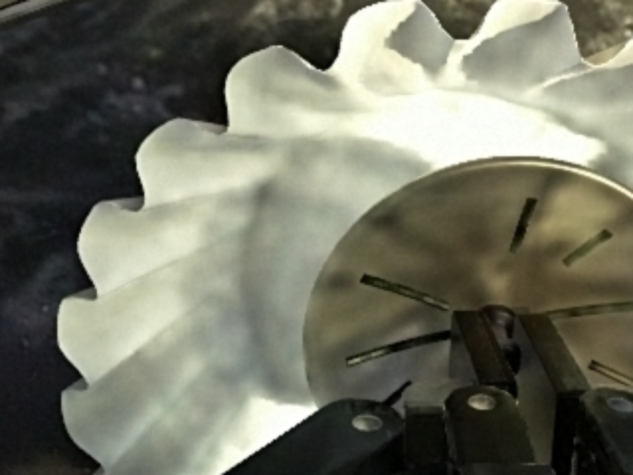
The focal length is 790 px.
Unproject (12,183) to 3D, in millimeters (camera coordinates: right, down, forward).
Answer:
(-81, -15, 215)

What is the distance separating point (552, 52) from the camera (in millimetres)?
135

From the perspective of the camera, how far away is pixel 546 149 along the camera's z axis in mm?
200

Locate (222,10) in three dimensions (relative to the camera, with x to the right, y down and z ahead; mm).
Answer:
(-23, -55, 192)

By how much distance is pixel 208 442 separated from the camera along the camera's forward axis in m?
0.204

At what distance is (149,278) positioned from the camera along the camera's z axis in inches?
6.97

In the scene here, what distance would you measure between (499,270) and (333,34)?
7.2 cm

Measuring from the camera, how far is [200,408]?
0.206 meters

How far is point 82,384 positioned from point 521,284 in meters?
0.094

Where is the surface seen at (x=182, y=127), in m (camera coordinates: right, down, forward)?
(-0.024, -0.020, 0.144)

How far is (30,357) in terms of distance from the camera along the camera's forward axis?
0.784 ft

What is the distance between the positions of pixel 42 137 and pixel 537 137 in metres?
0.128

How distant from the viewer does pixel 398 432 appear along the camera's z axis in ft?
0.375

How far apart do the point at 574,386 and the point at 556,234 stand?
1.41 inches

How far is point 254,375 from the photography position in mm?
223

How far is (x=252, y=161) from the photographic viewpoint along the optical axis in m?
0.182

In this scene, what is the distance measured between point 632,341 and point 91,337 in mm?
114

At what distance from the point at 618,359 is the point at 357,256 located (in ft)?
0.206
